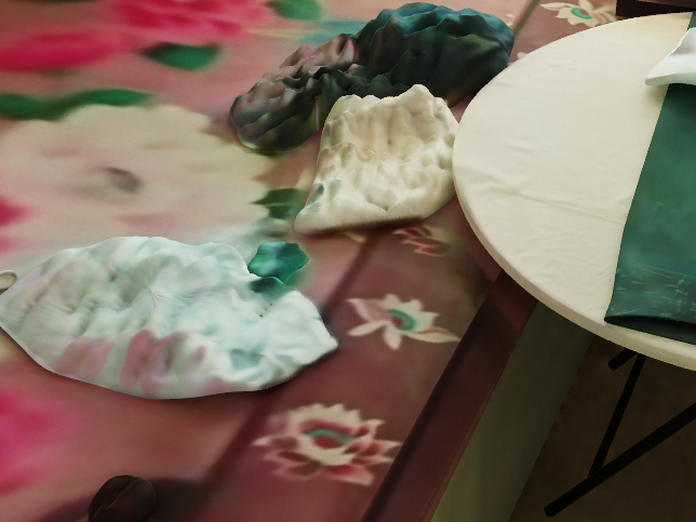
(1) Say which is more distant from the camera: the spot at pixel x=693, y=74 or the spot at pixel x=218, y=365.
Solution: the spot at pixel x=693, y=74
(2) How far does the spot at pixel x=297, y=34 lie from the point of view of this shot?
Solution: about 2.4 m
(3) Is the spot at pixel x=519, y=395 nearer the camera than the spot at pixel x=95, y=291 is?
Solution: nope
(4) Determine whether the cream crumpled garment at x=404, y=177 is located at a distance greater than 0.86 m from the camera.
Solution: yep
